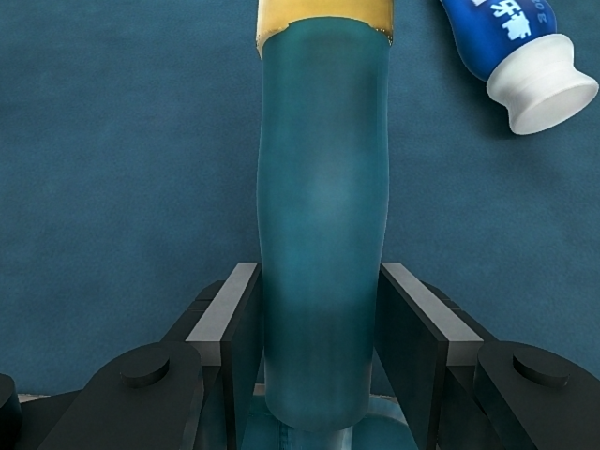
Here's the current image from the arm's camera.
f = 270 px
Give me the range from the camera to the spot at (x=24, y=243). Tell me briefly.
Answer:
13.5 cm, roughly.
Give me the range from the camera to the spot at (x=99, y=179). Tell me briefly.
Answer:
14.7 cm, roughly.
Give me the range from the camera to the spot at (x=253, y=178). Tell me briefly.
Answer:
14.7 cm, roughly.
Give me the range from the camera to the spot at (x=128, y=222). Tell me briefly.
Answer:
13.9 cm, roughly.
Give me the range from the camera to the spot at (x=409, y=249). Tell me briefly.
Answer:
13.5 cm, roughly.
Give me the range from the camera to the spot at (x=429, y=261). Tell me briefly.
Answer:
13.3 cm, roughly.
Depth of the spot at (x=140, y=113) from the viewer? Tell me briefly.
Answer:
About 16.0 cm.
